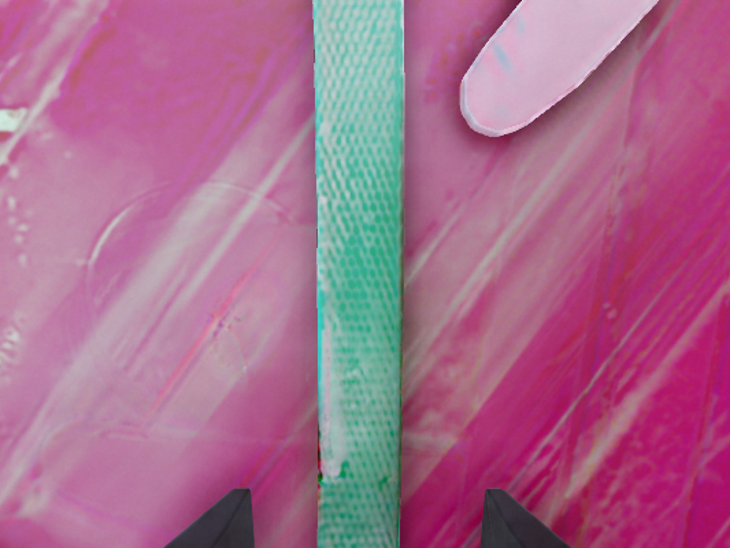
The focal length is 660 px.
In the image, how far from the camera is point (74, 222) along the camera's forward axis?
11.9 centimetres

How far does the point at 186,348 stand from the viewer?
0.398ft

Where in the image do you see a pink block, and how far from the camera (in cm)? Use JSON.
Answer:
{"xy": [549, 41], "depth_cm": 10.8}

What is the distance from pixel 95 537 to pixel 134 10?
0.316 ft

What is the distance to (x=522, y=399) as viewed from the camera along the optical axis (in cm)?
12.2

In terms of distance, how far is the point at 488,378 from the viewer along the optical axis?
0.400 feet

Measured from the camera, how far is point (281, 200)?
0.389ft

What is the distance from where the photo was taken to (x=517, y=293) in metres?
0.12

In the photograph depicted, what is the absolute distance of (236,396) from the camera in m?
0.12

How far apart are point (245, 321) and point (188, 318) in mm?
10

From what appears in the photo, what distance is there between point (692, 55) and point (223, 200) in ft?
0.29

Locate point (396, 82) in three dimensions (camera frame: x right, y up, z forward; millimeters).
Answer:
(5, 33, 114)

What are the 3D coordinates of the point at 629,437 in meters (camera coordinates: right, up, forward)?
(0.050, -0.031, 0.123)

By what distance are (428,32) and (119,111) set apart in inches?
2.21

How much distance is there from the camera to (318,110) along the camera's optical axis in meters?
0.12
